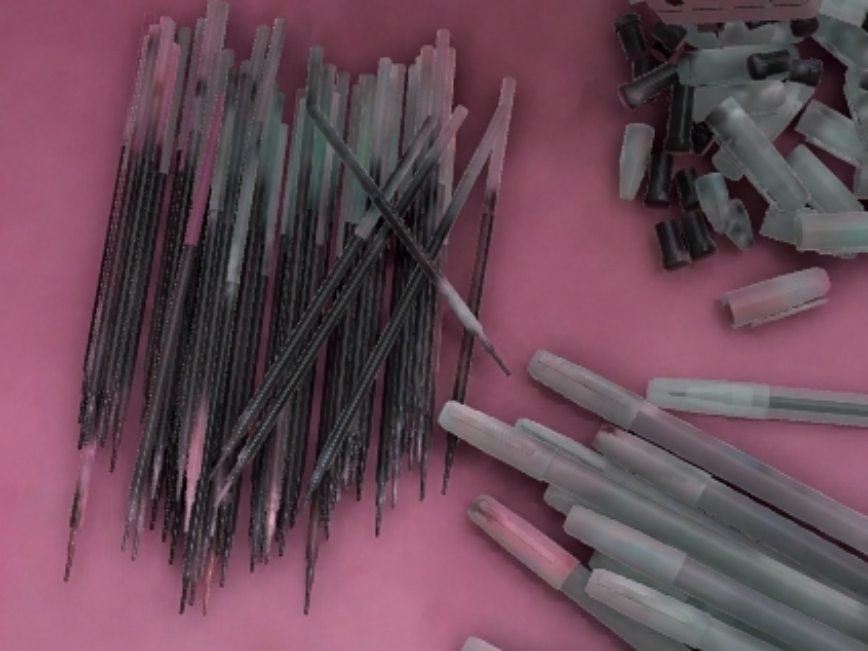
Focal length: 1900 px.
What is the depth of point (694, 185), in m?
0.582
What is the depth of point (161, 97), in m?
0.600
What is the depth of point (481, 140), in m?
0.600
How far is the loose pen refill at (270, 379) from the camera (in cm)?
58.2
